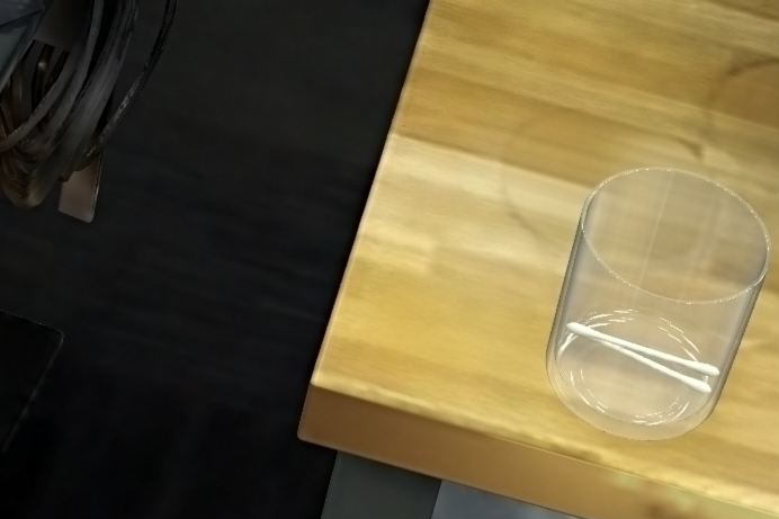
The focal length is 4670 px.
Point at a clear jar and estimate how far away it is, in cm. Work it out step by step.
Position in the image: (652, 236)
Edges: (610, 434), (696, 174)
Apparent span = sqrt((696 - 610)**2 + (434 - 174)**2) = 274 px
Physical span ~ 12.5 cm
Depth = focal length * physical span / apparent span = 4670 * 12.5 / 274 = 213.0 cm
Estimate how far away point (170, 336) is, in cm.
318.2
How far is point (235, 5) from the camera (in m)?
3.43
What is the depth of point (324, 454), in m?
3.13
